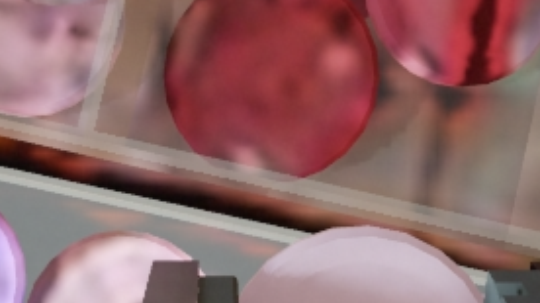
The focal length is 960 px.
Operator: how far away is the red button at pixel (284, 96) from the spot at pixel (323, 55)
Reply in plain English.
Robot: The segment joining the spot at pixel (323, 55) and the red button at pixel (284, 96) has a length of 0.7 centimeters.
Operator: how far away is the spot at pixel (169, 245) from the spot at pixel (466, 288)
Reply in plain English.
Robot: The segment joining the spot at pixel (466, 288) and the spot at pixel (169, 245) has a length of 4.6 centimeters.
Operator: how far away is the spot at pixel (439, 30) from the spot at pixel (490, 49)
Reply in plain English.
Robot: The segment joining the spot at pixel (490, 49) and the spot at pixel (439, 30) has a length of 0.7 centimeters.
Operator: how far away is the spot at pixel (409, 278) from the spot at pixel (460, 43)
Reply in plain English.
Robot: The segment joining the spot at pixel (460, 43) and the spot at pixel (409, 278) has a length of 4.6 centimeters.
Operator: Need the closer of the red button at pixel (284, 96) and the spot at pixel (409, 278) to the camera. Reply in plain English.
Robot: In the depth comparison of the red button at pixel (284, 96) and the spot at pixel (409, 278), the closer one is the spot at pixel (409, 278).
